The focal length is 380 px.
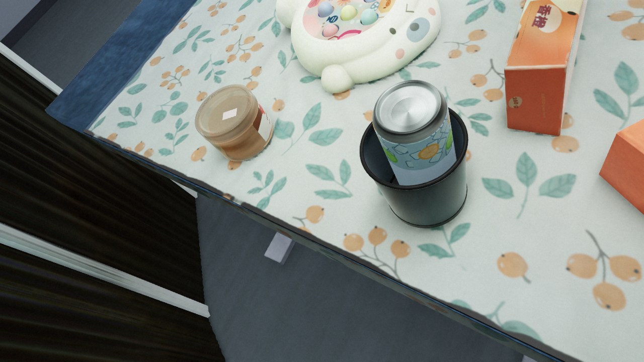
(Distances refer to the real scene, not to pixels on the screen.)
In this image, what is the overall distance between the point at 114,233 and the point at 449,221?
3.091 ft

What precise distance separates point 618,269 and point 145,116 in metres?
0.669

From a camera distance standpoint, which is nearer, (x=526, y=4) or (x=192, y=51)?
(x=526, y=4)

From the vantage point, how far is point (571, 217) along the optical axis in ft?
1.125

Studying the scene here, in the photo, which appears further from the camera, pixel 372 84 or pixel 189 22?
pixel 189 22

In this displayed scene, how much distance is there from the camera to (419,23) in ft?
1.613

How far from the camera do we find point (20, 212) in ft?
2.609

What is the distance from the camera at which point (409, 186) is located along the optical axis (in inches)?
12.16

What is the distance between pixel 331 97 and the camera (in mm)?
524

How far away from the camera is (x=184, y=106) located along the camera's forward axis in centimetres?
63.6

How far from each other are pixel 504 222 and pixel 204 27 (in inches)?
25.44

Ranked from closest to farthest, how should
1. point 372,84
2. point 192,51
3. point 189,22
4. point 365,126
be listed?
point 365,126 < point 372,84 < point 192,51 < point 189,22

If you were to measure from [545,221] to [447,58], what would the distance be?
0.790 feet

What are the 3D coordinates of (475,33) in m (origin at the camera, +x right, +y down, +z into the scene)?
(0.196, -0.189, 0.491)

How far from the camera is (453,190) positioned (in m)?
0.334

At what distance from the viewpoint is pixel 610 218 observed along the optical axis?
1.088 feet

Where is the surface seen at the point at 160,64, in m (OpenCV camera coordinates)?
(-0.307, -0.223, 0.732)
